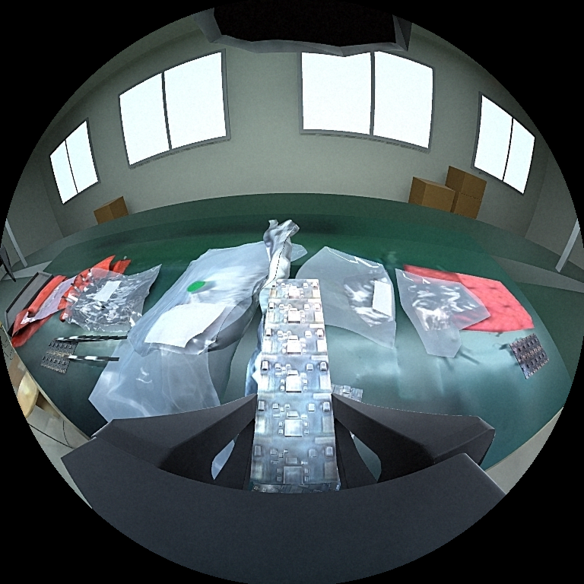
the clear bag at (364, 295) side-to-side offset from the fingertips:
right by 4.1 inches
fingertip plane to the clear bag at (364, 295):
7.5 inches
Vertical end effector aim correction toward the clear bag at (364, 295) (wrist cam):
up
